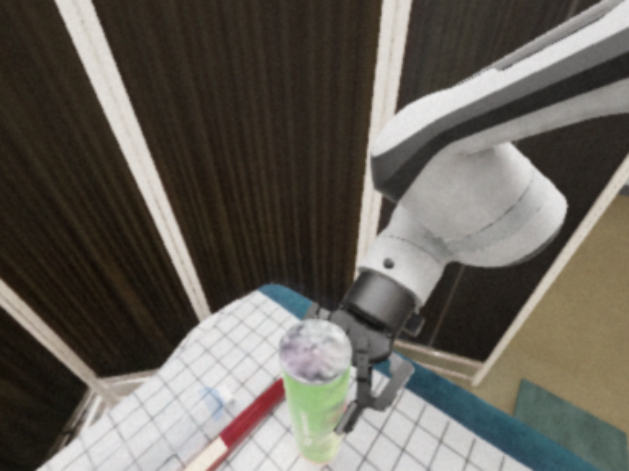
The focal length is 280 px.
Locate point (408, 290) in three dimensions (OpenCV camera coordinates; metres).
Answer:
(0.100, 0.062, 0.314)

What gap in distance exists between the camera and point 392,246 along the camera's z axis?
13.00 inches

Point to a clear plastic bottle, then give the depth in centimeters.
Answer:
(149,448), 35.9 centimeters

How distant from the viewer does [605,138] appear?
66.6cm

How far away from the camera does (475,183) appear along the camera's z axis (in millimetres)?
240

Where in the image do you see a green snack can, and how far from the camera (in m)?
[326,409], 0.250 m

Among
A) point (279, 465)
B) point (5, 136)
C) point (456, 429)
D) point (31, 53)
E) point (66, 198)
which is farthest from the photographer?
point (66, 198)

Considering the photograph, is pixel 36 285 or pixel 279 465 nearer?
pixel 279 465

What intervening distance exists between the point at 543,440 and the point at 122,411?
68.8 centimetres

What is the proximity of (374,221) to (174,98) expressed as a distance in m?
0.635

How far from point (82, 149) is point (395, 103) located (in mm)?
734

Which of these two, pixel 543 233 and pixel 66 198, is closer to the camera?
pixel 543 233

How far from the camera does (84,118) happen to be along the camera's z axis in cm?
57.8

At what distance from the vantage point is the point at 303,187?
816 mm

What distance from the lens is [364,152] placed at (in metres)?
0.812

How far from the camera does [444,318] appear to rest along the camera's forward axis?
1071mm

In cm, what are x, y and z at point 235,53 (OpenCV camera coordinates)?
(-16.9, -37.2, 60.4)

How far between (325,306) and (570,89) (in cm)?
105.1

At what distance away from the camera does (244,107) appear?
66.2cm
